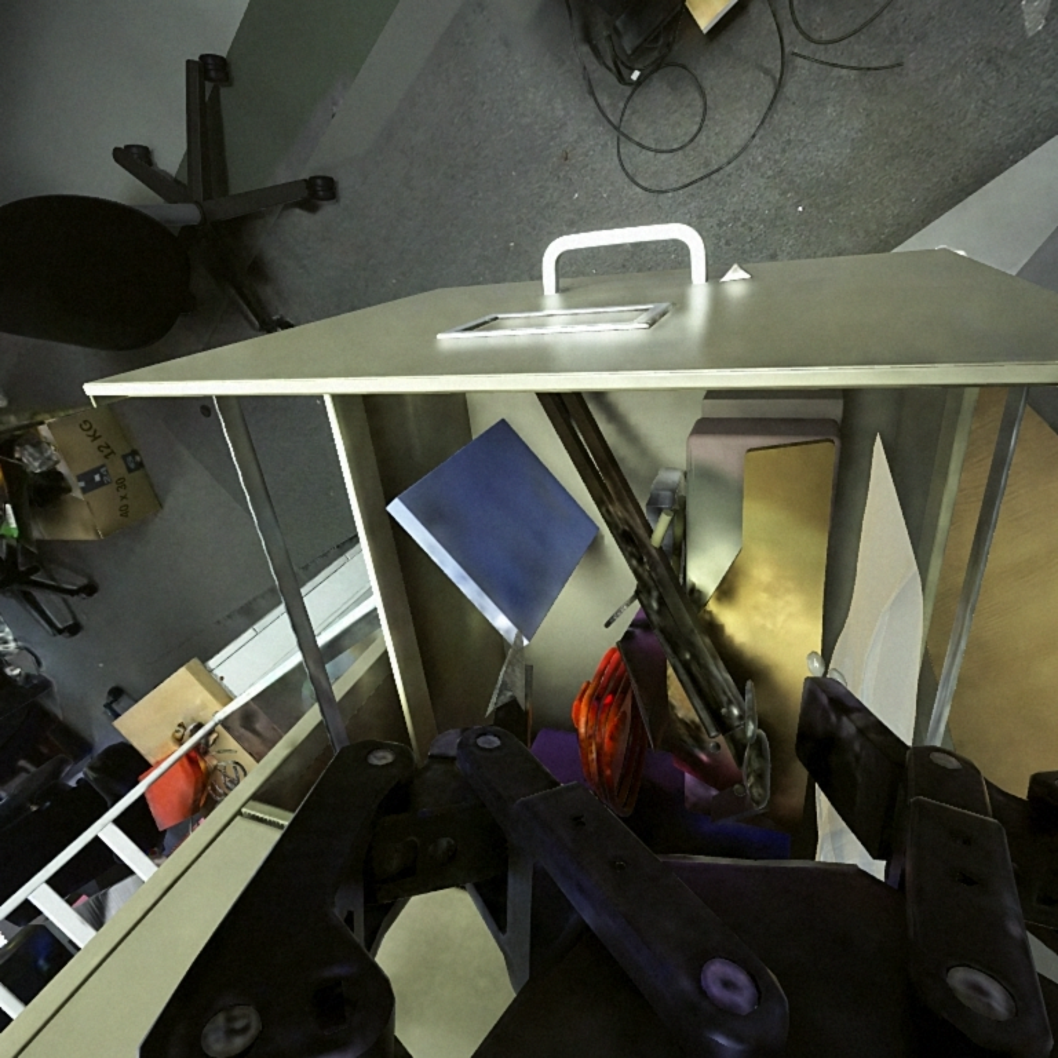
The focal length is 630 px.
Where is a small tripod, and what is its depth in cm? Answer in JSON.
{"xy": [612, 485], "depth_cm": 41.7}
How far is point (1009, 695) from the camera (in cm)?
60.8
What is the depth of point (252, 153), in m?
1.613
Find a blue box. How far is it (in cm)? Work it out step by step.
Pixel: (473, 513)
Opposite edges: (443, 462), (561, 590)
Size in pixels = sqrt((561 - 443)^2 + (590 - 462)^2) = 174 px
Real size ≈ 12.5 cm
Distance from the camera = focal length * real size / size in pixels = 630 * 12.5 / 174 = 45.3 cm
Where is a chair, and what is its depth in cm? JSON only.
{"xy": [66, 269], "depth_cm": 138.3}
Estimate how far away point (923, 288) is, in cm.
24.4
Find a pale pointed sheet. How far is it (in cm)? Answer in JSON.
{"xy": [880, 626], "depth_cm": 27.1}
